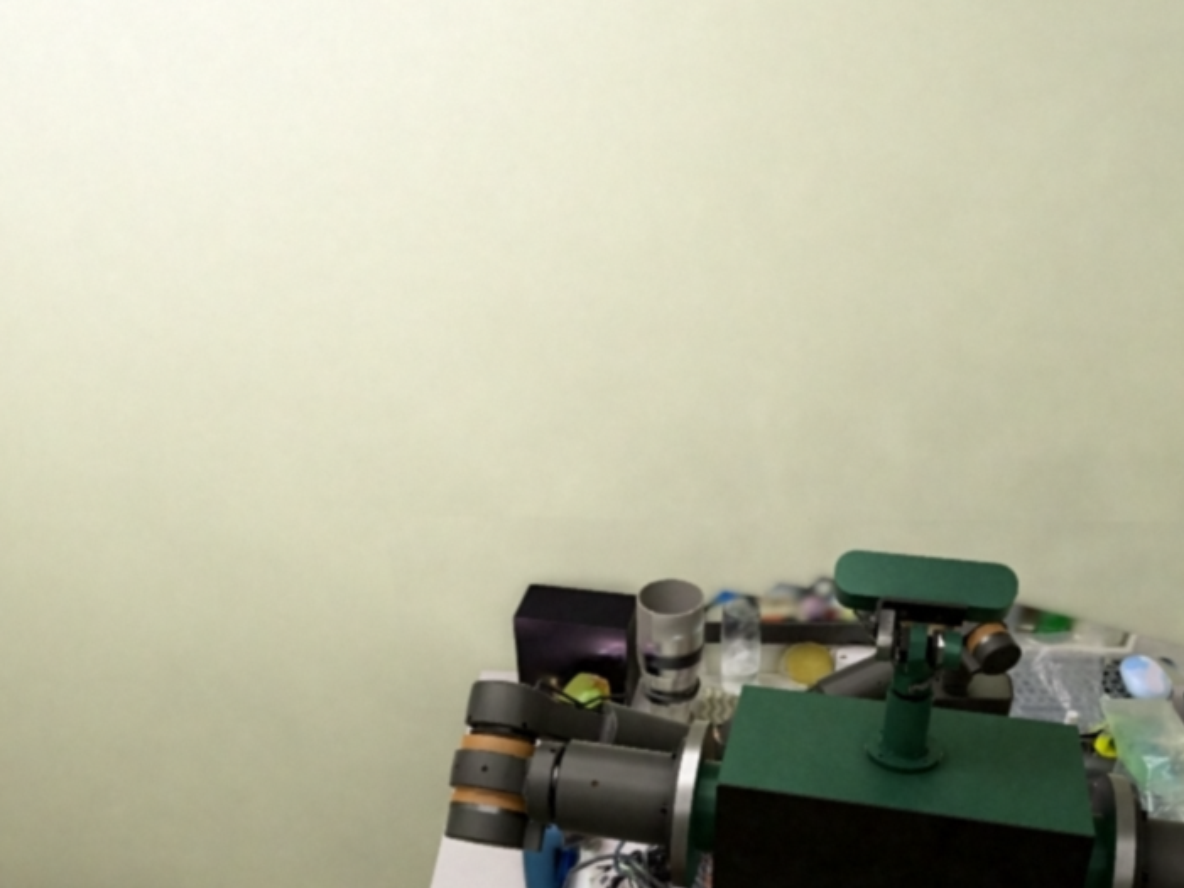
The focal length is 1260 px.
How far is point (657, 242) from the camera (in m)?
1.699
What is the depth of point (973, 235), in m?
1.653
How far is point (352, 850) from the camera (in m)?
2.437
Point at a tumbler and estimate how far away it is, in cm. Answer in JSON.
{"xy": [671, 649], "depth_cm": 187.0}
